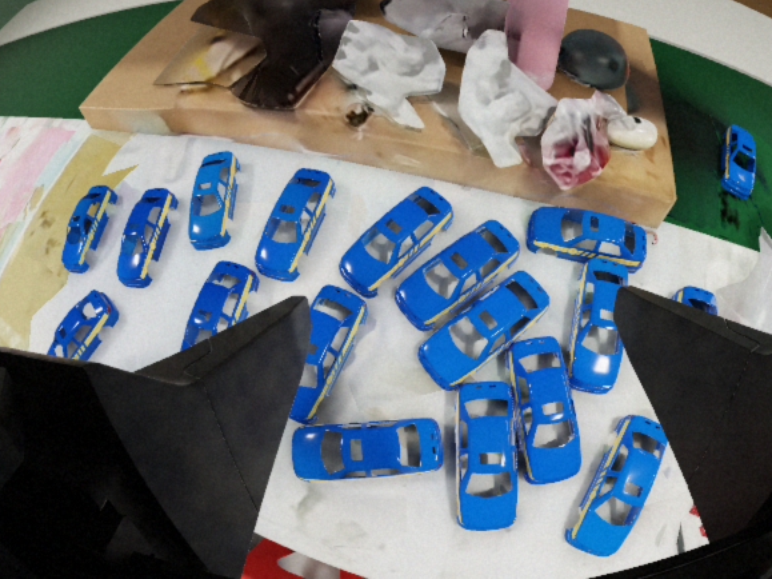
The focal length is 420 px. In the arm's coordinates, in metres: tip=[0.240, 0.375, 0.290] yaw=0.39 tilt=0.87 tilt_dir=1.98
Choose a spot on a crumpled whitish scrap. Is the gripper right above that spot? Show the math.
Crumpled whitish scrap: pixel (503, 108)
Going straight down, the gripper lands at: (445, 417)
Gap right in the image ≈ 0.070 m
Gap up in the image ≈ 0.275 m
Image right, in the arm's axes = (cos(yaw), sin(yaw)) = (cos(0.39), sin(0.39)) = (0.925, 0.380)
Image up, in the arm's axes = (-sin(yaw), cos(yaw)) = (-0.380, 0.925)
Move = gap right * image right + gap up * image up = 0.070 * (0.925, 0.380) + 0.275 * (-0.380, 0.925) = (-0.040, 0.281) m
Goal = tip + move = (0.240, 0.375) + (-0.040, 0.281) = (0.200, 0.656) m
Length of the move = sqrt((-0.040)^2 + 0.281^2) = 0.284 m
Lined up (within 0.02 m)? 0.284 >= 0.02, so no
